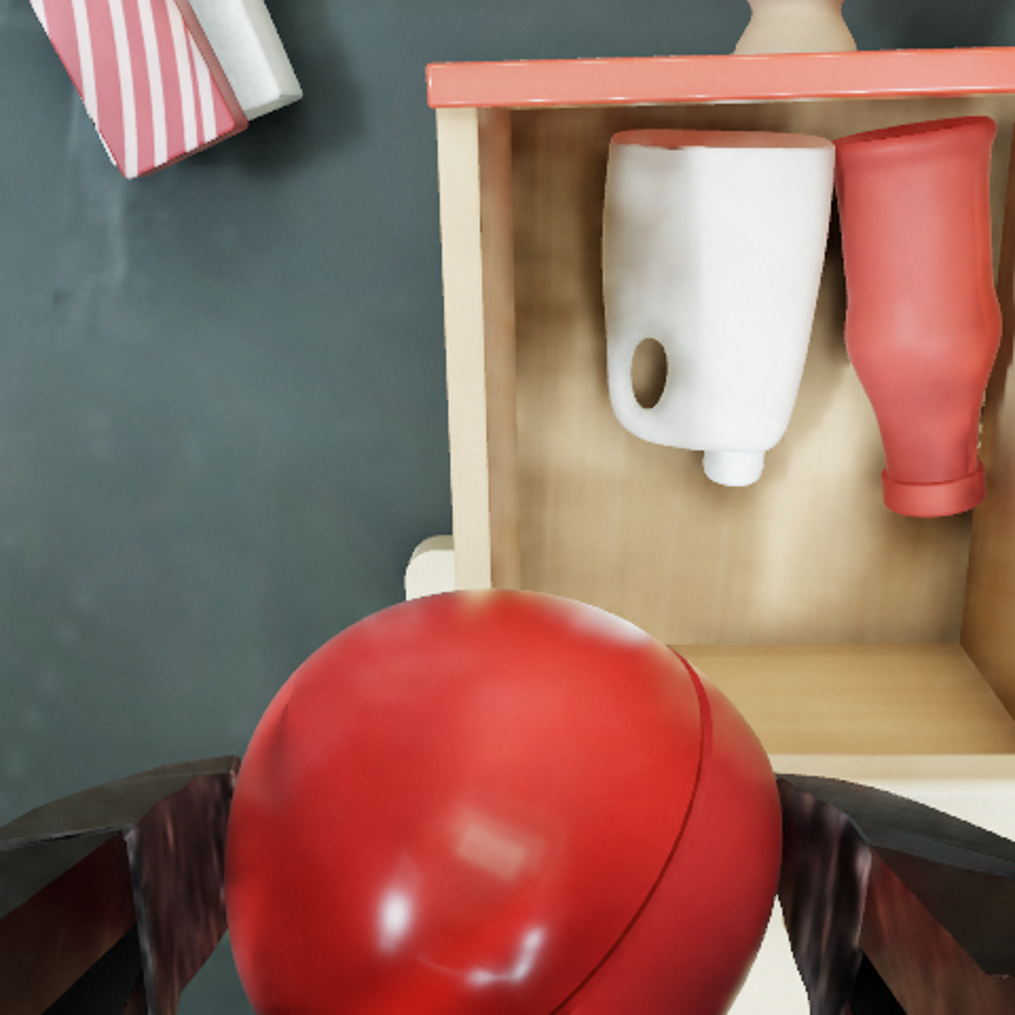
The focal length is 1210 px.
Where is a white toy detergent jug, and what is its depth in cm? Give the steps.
Pixel: (717, 261)
Endpoints: (697, 450), (723, 131)
Apparent size = sqrt((723 - 697)**2 + (450 - 131)**2) = 320 px
Real size ~ 6.0 cm
Depth = focal length * real size / apparent size = 1210 * 6.0 / 320 = 22.7 cm
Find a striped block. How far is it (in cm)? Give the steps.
Pixel: (163, 94)
Endpoints: (78, 95), (205, 31)
Apparent size = sqrt((205 - 78)**2 + (95 - 31)**2) = 142 px
Real size ~ 2.6 cm
Depth = focal length * real size / apparent size = 1210 * 2.6 / 142 = 22.2 cm
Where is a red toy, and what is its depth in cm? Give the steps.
Pixel: (931, 250)
Endpoints: (913, 122), (934, 515)
Apparent size = sqrt((934 - 913)**2 + (515 - 122)**2) = 394 px
Real size ~ 7.5 cm
Depth = focal length * real size / apparent size = 1210 * 7.5 / 394 = 23.0 cm
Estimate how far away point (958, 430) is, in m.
0.233
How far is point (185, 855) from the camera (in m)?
0.118
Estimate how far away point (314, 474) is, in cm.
27.8
